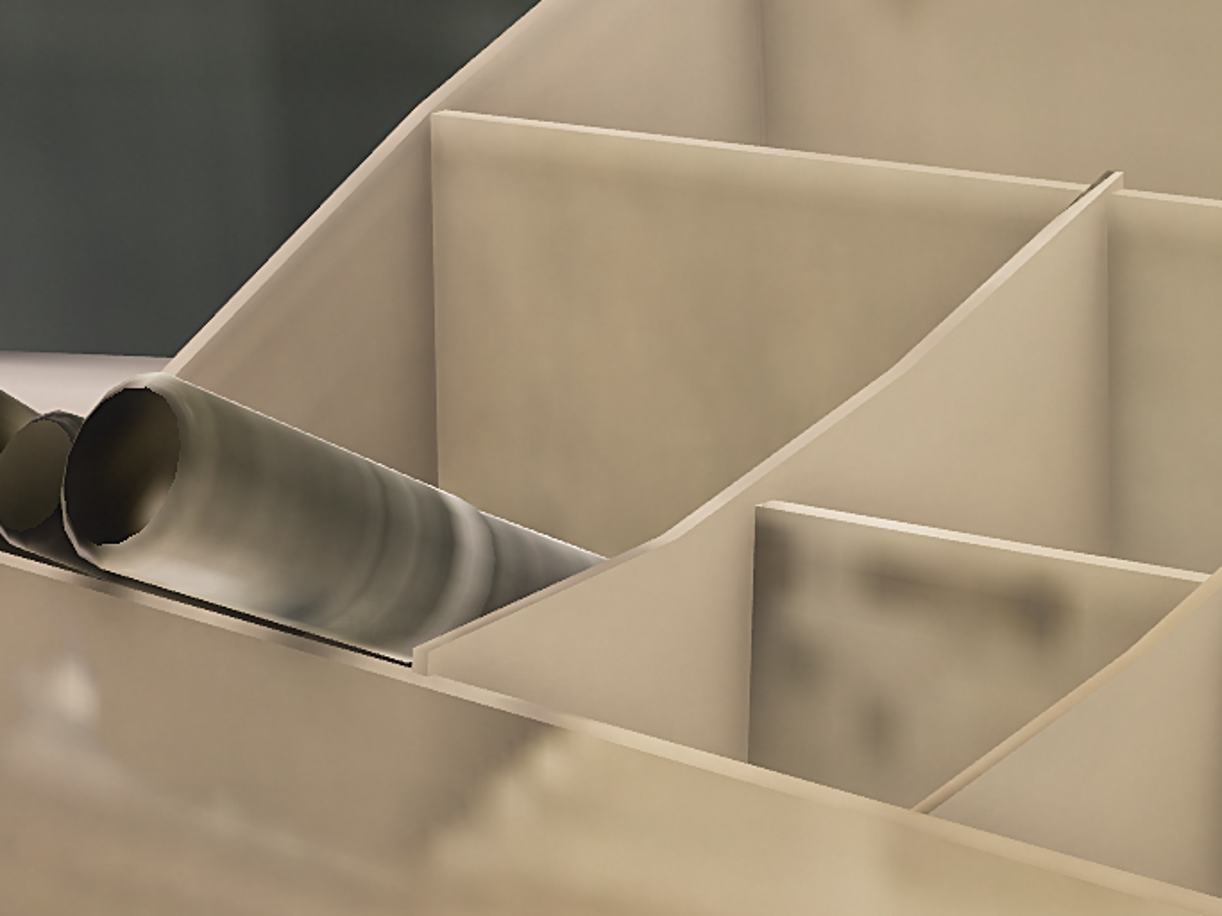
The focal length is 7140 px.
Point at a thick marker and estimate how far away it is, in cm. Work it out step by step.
Location: (347, 542)
Edge pixels: (288, 625), (359, 456)
Apparent span = sqrt((359 - 288)^2 + (625 - 456)^2) = 183 px
Physical span ≈ 1.8 cm
Distance = focal length * physical span / apparent span = 7140 * 1.8 / 183 = 70.2 cm
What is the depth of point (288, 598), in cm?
67.8
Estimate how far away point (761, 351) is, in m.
0.771
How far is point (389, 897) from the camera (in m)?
0.678
